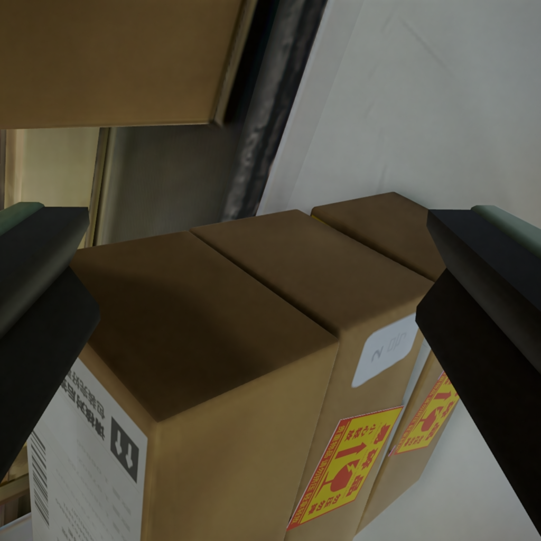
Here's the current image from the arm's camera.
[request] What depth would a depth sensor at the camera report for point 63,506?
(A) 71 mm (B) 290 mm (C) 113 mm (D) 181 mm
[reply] D
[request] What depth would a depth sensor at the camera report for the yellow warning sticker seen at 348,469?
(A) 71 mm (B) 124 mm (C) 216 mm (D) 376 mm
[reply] C
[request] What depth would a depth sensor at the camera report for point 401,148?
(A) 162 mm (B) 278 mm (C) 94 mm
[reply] B
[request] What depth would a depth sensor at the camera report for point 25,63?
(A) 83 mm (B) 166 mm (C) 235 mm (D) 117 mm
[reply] C
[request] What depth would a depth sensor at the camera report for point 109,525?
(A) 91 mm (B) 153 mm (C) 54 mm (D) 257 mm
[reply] B
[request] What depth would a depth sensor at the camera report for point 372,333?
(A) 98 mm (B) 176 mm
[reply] B
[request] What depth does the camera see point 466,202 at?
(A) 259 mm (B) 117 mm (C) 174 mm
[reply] A
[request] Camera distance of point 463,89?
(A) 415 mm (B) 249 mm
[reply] B
